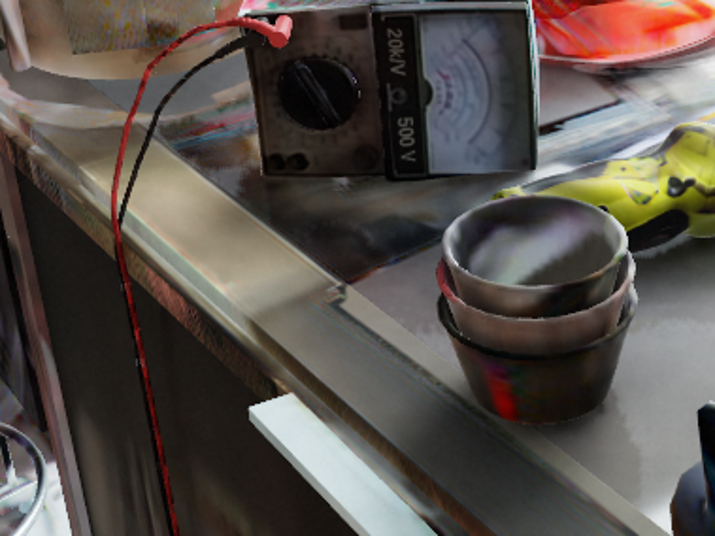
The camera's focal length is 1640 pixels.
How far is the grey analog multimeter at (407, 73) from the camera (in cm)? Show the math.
Actual size ≈ 16.8 cm
Opposite edges: (253, 97), (537, 54)
Size in pixels = √((537 − 253)² + (97 − 54)²) = 287 px
Distance from the camera = focal length × actual size / size in pixels = 1640 × 16.8 / 287 = 96.0 cm
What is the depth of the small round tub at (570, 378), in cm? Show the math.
Actual size ≈ 7.2 cm
Opposite edges: (458, 358), (620, 353)
Size in pixels = √((620 − 458)² + (358 − 353)²) = 162 px
Distance from the camera = focal length × actual size / size in pixels = 1640 × 7.2 / 162 = 72.9 cm
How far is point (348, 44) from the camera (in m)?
0.935
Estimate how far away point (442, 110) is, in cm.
94.1
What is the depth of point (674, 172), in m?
0.849
